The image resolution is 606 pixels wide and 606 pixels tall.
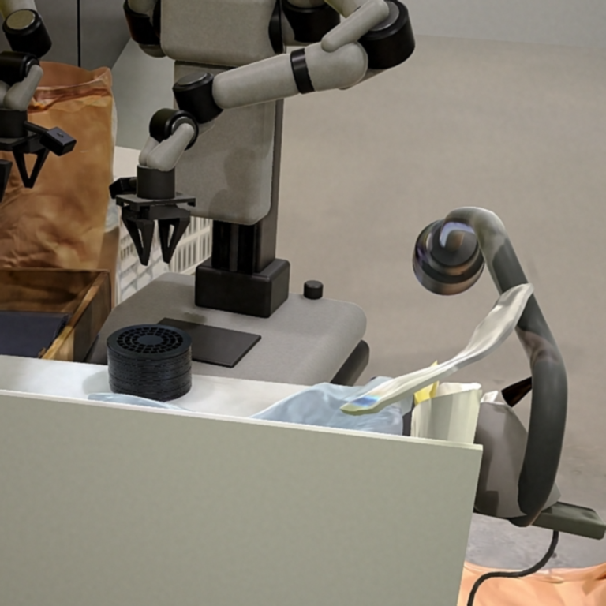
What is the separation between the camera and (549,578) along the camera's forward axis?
1611mm

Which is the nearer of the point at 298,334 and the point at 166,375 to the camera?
the point at 166,375

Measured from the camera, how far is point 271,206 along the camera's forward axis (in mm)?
2074

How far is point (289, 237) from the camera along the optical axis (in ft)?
10.576

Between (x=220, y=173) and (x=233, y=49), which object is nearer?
(x=233, y=49)

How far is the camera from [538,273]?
9.989 feet

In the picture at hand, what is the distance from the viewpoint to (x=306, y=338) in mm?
2004

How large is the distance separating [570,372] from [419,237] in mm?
1402

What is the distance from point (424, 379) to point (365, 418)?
16.02 inches

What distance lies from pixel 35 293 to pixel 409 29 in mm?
801

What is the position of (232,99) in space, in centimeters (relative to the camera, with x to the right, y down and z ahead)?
(-10.2, -29.4, 155.0)

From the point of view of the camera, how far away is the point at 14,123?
1.688 m

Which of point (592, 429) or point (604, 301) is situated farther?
point (604, 301)

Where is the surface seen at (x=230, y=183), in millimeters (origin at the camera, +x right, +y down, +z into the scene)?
(-128, -210, 1882)

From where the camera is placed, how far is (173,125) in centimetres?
153.0

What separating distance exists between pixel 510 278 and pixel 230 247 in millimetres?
1330

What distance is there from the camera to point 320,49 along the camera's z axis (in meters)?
1.516
